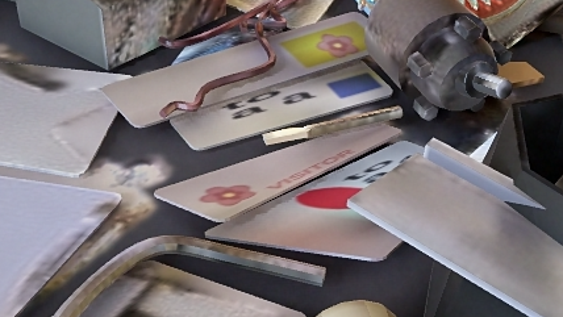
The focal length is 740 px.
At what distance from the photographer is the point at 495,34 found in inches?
9.25

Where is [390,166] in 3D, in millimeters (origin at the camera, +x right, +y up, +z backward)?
(27, -2, -185)

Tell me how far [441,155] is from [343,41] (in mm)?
107

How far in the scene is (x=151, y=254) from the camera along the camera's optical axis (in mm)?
159

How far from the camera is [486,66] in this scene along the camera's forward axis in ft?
0.622

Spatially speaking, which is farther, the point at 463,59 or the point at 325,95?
the point at 325,95

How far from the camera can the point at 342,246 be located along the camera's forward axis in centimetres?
16.2

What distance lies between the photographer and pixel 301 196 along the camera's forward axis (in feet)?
0.582

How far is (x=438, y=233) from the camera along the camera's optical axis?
11.9 cm

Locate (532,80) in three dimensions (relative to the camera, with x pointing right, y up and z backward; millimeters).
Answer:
(75, 23, -221)

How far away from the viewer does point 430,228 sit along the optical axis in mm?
120

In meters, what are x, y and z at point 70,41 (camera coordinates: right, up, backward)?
(-0.063, 0.035, -0.222)

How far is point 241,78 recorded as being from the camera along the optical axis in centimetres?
20.7

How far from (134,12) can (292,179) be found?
7.7cm

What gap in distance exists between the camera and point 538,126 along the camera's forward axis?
14.1cm

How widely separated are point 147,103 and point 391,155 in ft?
0.220

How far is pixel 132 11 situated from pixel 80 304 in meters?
0.101

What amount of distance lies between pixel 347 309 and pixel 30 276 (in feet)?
0.233
